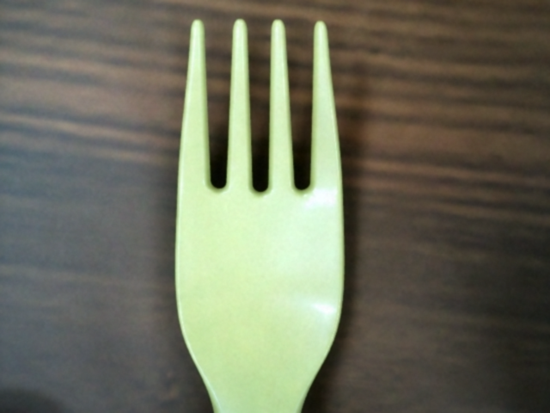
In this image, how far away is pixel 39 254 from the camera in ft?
0.280

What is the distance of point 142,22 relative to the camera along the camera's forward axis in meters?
0.079

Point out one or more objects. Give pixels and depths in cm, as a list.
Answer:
- yellow fork (254,347): 8.2 cm

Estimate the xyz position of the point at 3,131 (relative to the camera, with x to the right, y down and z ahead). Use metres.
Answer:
(-0.041, -0.011, 0.082)

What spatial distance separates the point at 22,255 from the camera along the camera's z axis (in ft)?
0.281

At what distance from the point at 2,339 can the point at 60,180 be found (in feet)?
0.094

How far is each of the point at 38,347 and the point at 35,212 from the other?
0.023 metres

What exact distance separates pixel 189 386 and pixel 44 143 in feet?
0.148

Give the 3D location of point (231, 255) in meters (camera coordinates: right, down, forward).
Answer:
(-0.007, 0.007, 0.082)

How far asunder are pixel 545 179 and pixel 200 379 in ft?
0.208

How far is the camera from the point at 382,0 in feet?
0.257

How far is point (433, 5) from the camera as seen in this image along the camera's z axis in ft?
0.257

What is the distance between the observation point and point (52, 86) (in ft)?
0.265

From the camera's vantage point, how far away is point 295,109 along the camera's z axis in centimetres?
8.1

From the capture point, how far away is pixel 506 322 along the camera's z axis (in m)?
0.087
